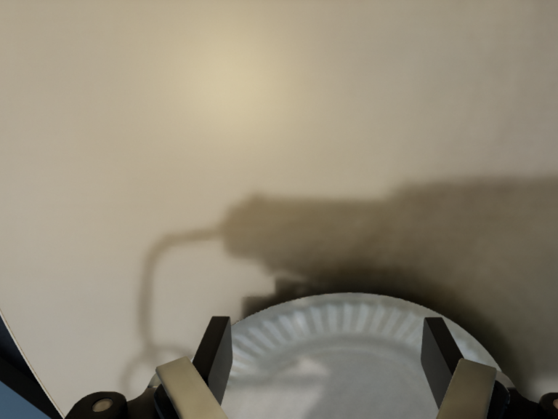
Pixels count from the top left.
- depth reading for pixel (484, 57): 22.3 cm
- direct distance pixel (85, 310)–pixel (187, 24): 17.7 cm
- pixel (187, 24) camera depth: 23.2 cm
